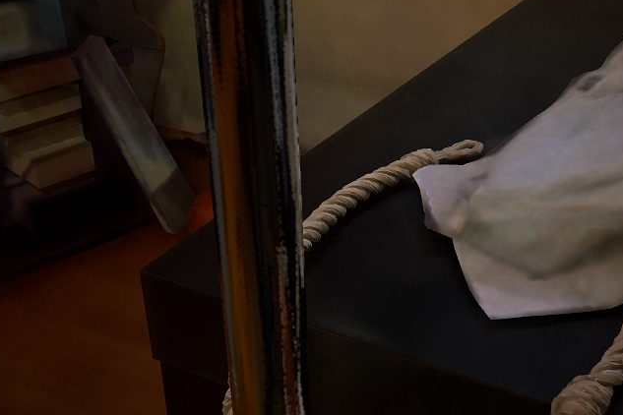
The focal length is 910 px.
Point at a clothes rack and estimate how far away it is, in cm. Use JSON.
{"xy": [232, 60], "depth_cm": 21.1}
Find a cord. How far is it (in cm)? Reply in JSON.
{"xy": [598, 389], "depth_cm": 31.0}
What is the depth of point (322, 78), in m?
1.483
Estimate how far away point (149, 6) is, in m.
1.588
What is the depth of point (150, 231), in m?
1.344
